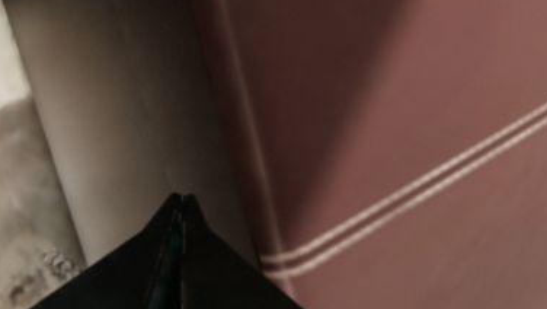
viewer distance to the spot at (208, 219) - 17.3 cm
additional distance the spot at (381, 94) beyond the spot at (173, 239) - 5.2 cm
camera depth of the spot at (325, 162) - 15.4 cm
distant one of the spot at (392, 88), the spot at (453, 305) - The spot at (453, 305)
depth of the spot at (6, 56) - 42.1 cm
